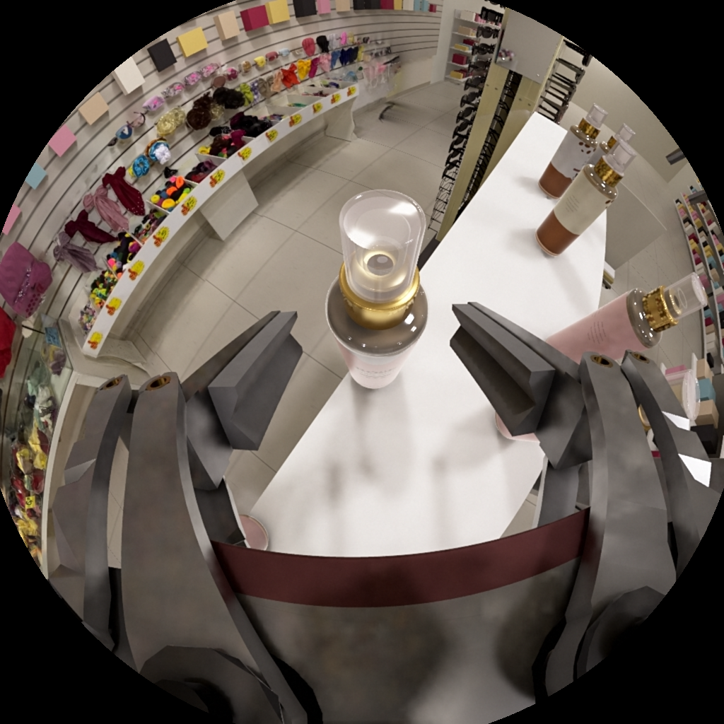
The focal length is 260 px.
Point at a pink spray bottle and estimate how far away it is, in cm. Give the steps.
Location: (378, 340)
Endpoints: (328, 322), (424, 329)
Apparent size = √((424 − 328)² + (329 − 322)²) = 96 px
Actual size ≈ 3.7 cm
Distance = focal length × actual size / apparent size = 260 × 3.7 / 96 = 10.0 cm
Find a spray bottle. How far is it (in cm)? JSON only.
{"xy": [580, 216], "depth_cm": 16.5}
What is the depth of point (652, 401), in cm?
2.7
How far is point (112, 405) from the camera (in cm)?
3.5
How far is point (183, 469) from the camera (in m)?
0.025
